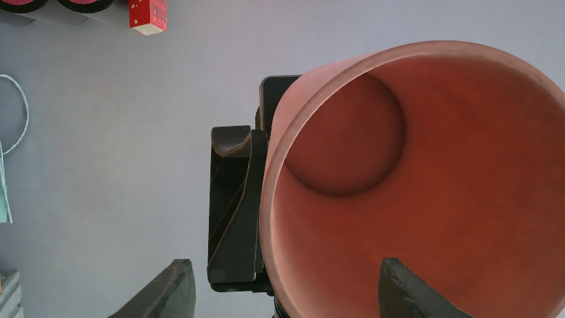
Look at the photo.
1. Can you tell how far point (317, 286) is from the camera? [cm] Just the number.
19.6
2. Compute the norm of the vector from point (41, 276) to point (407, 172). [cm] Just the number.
72.0
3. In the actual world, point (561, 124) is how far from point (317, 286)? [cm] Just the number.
8.1
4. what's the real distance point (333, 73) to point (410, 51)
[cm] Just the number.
2.1
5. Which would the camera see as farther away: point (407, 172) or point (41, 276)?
point (41, 276)
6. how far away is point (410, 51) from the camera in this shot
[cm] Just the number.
15.5
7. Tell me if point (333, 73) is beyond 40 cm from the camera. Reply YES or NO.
NO
